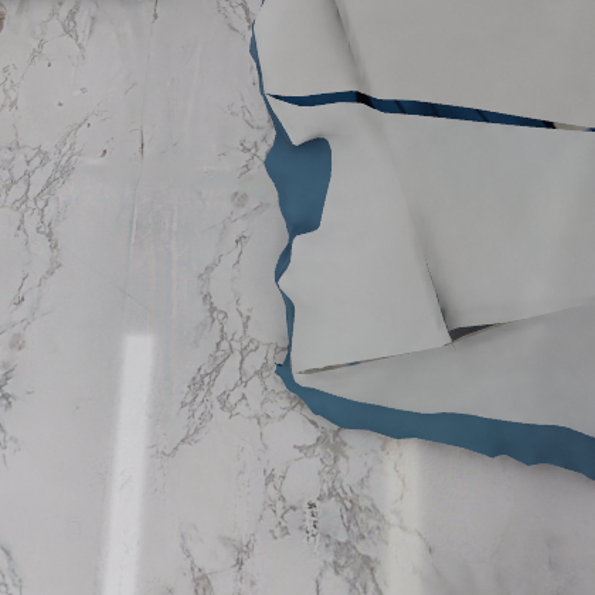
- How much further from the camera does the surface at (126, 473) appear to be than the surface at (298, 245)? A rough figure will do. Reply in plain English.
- About 10 cm.
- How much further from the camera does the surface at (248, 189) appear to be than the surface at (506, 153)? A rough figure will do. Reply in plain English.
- About 14 cm.
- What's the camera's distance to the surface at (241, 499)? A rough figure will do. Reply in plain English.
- Maybe 42 cm.
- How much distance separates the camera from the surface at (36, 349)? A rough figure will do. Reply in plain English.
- The camera is 44 cm from the surface at (36, 349).
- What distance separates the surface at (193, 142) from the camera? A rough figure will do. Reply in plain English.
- Estimated at 45 cm.
